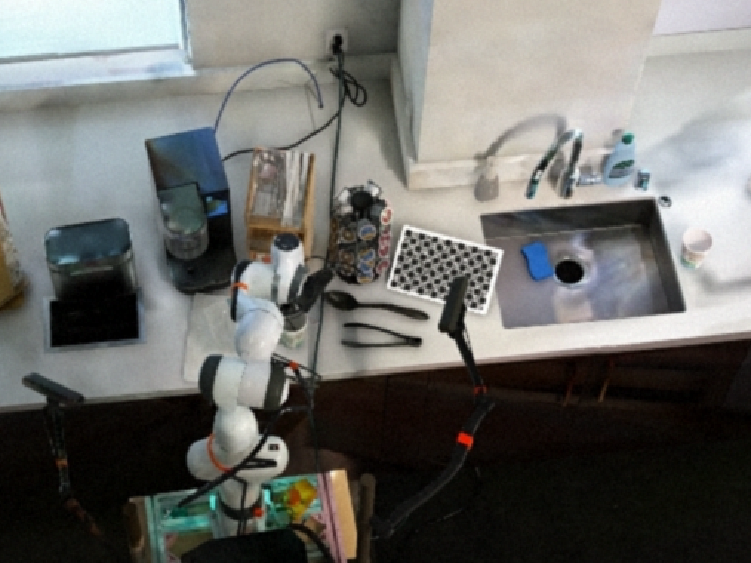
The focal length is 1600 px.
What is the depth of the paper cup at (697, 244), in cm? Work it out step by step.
Actual span ≈ 12.3 cm
Opposite edges: (694, 269), (699, 228)
Span in pixels = √((699 − 694)² + (269 − 228)²) = 41 px
Distance = focal length × actual span / span in pixels = 1600 × 12.3 / 41 = 480.0 cm
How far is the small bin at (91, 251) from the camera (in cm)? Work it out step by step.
Actual span ≈ 24.1 cm
Opposite edges: (49, 267), (134, 253)
Span in pixels = √((134 − 49)² + (267 − 253)²) = 86 px
Distance = focal length × actual span / span in pixels = 1600 × 24.1 / 86 = 448.4 cm
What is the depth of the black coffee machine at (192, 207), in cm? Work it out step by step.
Actual span ≈ 35.6 cm
Opposite edges: (178, 133), (202, 252)
Span in pixels = √((202 − 178)² + (252 − 133)²) = 121 px
Distance = focal length × actual span / span in pixels = 1600 × 35.6 / 121 = 470.7 cm
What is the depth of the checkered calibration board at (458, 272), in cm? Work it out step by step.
Actual span ≈ 29.6 cm
Opposite edges: (395, 256), (494, 282)
Span in pixels = √((494 − 395)² + (282 − 256)²) = 102 px
Distance = focal length × actual span / span in pixels = 1600 × 29.6 / 102 = 464.3 cm
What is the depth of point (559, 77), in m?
4.49
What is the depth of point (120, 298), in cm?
466.7
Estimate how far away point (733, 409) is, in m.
5.04
